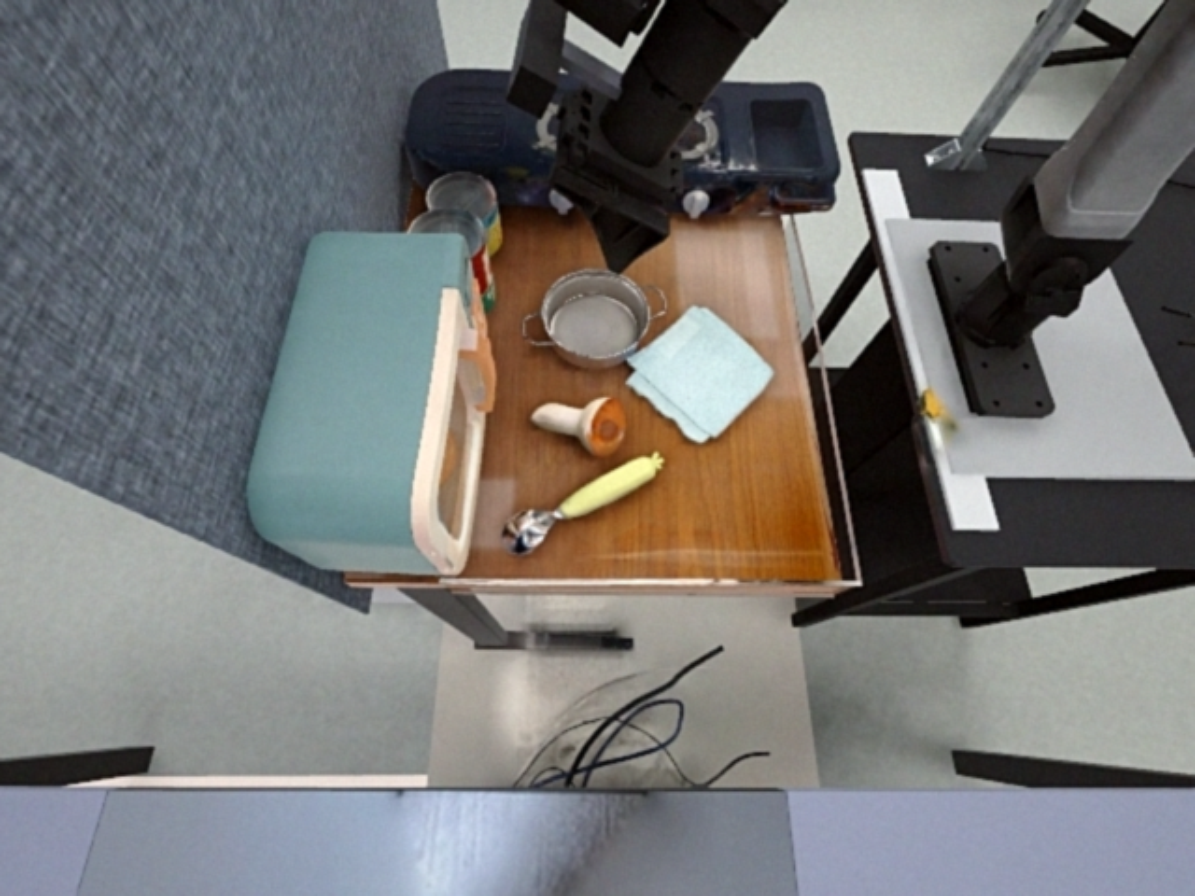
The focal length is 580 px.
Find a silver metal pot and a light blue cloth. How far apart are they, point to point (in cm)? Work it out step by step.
Silver metal pot: at (613, 310), depth ≈ 57.6 cm
Light blue cloth: at (714, 370), depth ≈ 54.3 cm
Offset in the image plane ≈ 11.3 cm
Depth offset = 57.6 - 54.3 = 3.3 cm
Distance = sqrt(offset in the image plane^2 + depth offset^2) = sqrt(11.3^2 + 3.3^2) = 11.8 cm
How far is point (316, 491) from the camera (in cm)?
33.5
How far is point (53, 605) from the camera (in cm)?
108.2
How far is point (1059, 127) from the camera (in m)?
1.755
